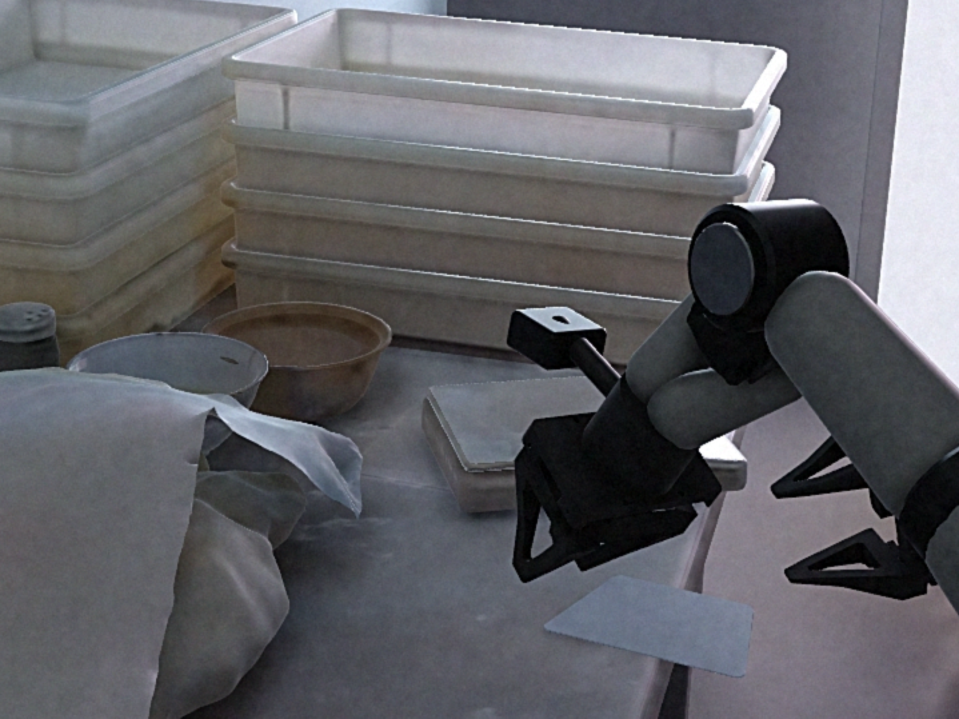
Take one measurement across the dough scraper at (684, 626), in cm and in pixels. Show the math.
True size ~ 11.5 cm
Edges: (579, 600), (749, 643)
Size in pixels = sqrt((749 - 579)**2 + (643 - 600)**2) = 175 px
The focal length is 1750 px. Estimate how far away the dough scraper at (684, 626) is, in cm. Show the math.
Distance = focal length * true size / size in pixels = 1750 * 11.5 / 175 = 115.0 cm
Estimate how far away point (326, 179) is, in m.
1.521
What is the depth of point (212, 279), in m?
1.632
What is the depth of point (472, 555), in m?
1.193
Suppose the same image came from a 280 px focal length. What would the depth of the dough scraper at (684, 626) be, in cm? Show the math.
Distance = focal length * true size / size in pixels = 280 * 11.5 / 175 = 18.4 cm
